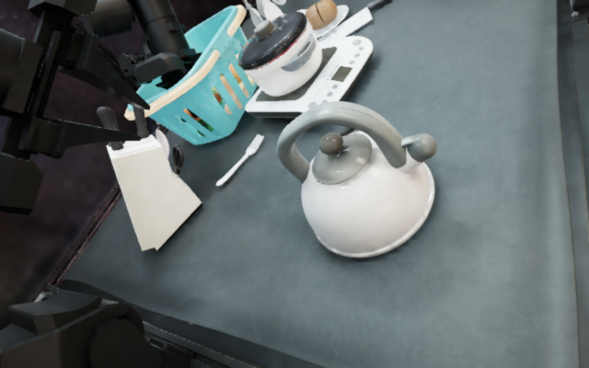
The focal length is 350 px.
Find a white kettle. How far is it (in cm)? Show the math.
Location: (358, 213)
Edge pixels: (334, 101), (401, 244)
Size in the image = √((401 - 334)² + (244 - 101)²) = 158 px
Real size ≈ 13.2 cm
Distance = focal length · real size / size in the image = 350 · 13.2 / 158 = 29.2 cm
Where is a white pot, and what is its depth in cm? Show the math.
Location: (294, 60)
Edge pixels: (259, 87), (318, 41)
Size in the image = √((318 - 259)² + (87 - 41)²) = 75 px
Real size ≈ 10.6 cm
Distance = focal length · real size / size in the image = 350 · 10.6 / 75 = 49.5 cm
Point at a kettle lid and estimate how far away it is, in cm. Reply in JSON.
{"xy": [343, 158], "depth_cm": 28.6}
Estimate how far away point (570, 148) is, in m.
0.272
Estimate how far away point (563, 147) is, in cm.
27.6
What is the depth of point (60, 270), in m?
0.625
